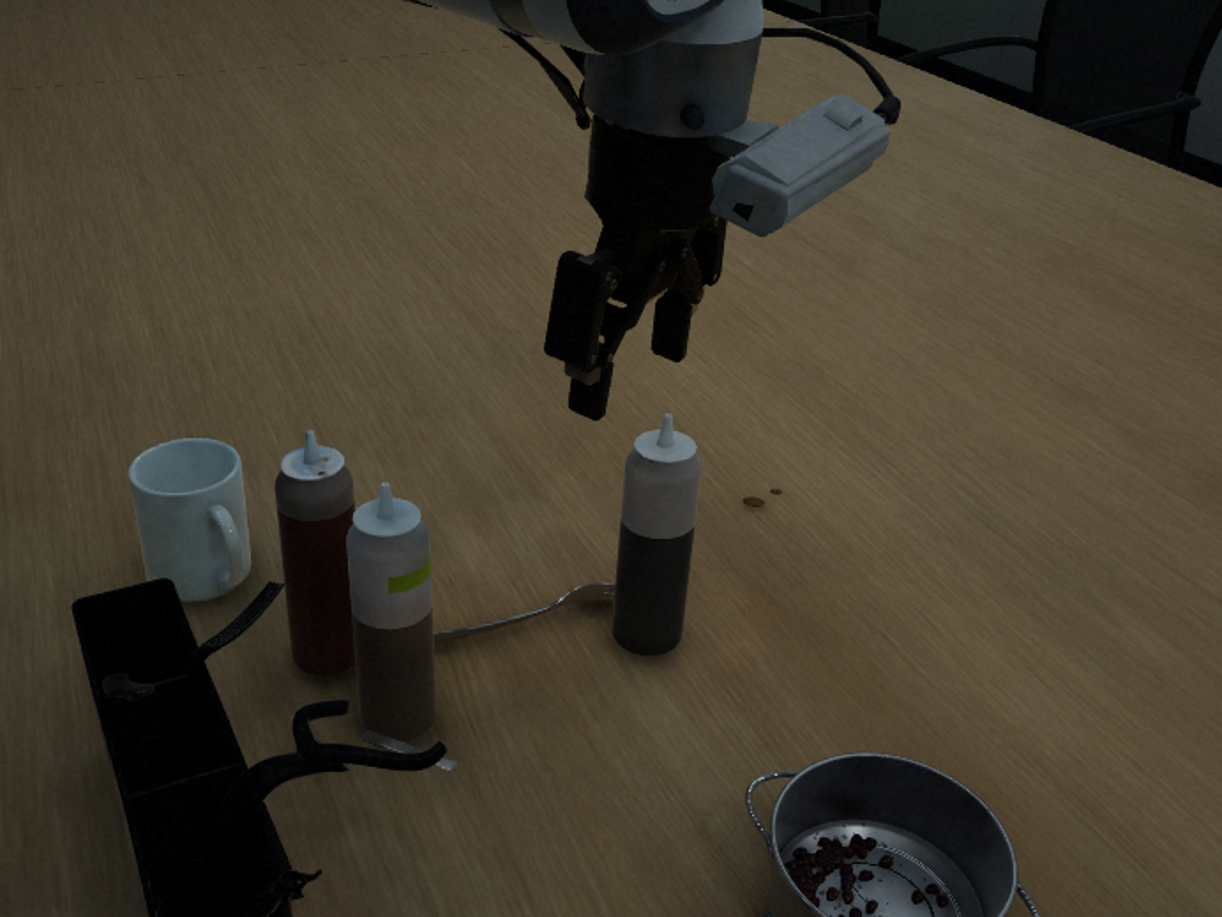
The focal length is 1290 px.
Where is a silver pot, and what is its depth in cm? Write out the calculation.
Location: (922, 813)
Edge pixels: (761, 834), (1008, 834)
Span in the image = 1008 - 761 = 247 px
Physical span ≈ 12.4 cm
Distance = focal length × physical span / span in the image = 1290 × 12.4 / 247 = 64.8 cm
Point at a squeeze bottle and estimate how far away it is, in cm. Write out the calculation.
Location: (641, 566)
Edge pixels: (618, 552), (690, 560)
Span in the image = √((690 - 618)² + (560 - 552)²) = 72 px
Physical span ≈ 4.6 cm
Distance = focal length × physical span / span in the image = 1290 × 4.6 / 72 = 82.4 cm
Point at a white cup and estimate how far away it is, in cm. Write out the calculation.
Location: (191, 525)
Edge pixels: (181, 438), (198, 600)
Span in the image = √((198 - 181)² + (600 - 438)²) = 163 px
Physical span ≈ 11.6 cm
Distance = focal length × physical span / span in the image = 1290 × 11.6 / 163 = 91.8 cm
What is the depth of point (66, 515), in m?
1.01
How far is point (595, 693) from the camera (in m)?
0.83
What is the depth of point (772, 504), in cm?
102.4
